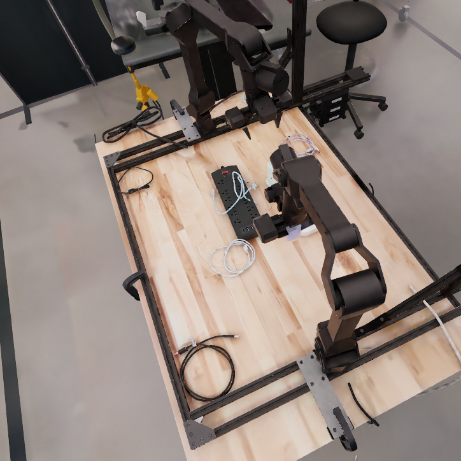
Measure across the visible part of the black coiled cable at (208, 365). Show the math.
Real span ≈ 15.1 cm
Opposite edges: (206, 339), (212, 400)
Span in the image = √((212 − 206)² + (400 − 339)²) = 61 px
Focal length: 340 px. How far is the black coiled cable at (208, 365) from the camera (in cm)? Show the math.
Depth = focal length × real span ÷ span in the image = 340 × 15.1 ÷ 61 = 84.2 cm
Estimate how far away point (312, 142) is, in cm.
121.2
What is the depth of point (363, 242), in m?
1.017
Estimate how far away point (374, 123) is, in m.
2.431
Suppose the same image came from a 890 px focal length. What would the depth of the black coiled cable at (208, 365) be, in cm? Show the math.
Depth = focal length × real span ÷ span in the image = 890 × 15.1 ÷ 61 = 220.3 cm
